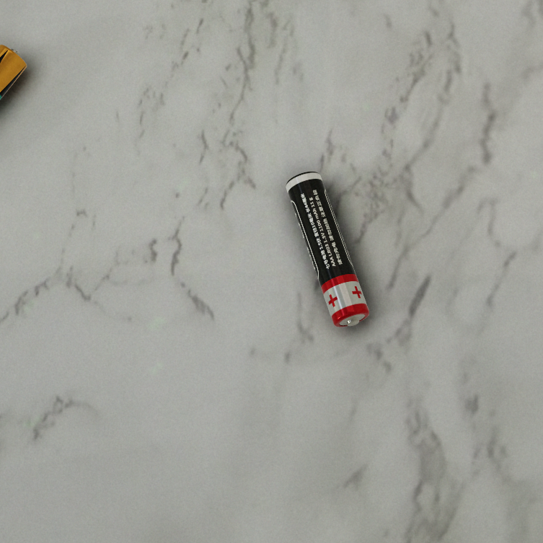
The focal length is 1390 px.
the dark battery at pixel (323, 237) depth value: 38 centimeters
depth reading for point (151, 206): 40 centimeters
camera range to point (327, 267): 37 centimeters
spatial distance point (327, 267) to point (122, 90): 9 centimeters
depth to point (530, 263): 38 centimeters
